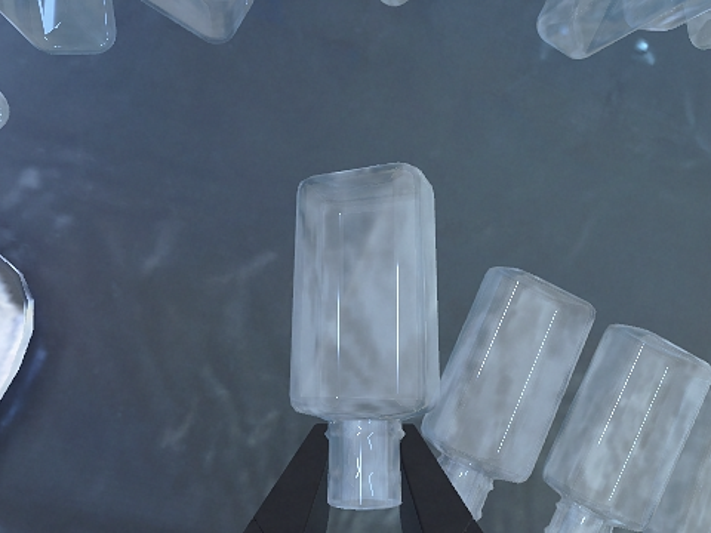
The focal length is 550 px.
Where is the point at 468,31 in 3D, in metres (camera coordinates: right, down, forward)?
(0.038, -0.079, 0.185)

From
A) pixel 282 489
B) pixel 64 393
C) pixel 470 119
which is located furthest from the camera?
pixel 470 119

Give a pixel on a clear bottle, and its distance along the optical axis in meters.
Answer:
[350,290], 0.132 meters

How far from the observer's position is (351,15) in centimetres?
17.7

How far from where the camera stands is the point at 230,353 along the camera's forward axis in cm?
17.2

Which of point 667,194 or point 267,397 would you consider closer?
point 267,397

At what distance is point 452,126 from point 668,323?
0.363 feet

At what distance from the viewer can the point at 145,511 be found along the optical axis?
0.168 meters

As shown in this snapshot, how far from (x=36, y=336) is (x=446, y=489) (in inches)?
4.81

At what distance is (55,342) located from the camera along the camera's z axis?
0.162m

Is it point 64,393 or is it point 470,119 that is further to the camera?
point 470,119

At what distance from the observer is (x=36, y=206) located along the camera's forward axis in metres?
0.160

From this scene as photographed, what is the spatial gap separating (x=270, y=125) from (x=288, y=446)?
101mm

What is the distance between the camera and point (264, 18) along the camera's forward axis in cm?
17.2

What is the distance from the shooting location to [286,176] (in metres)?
0.174

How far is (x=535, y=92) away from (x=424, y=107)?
0.135 feet

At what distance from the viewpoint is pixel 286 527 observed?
106 mm

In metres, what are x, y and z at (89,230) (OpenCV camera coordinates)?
(-0.077, -0.011, 0.163)
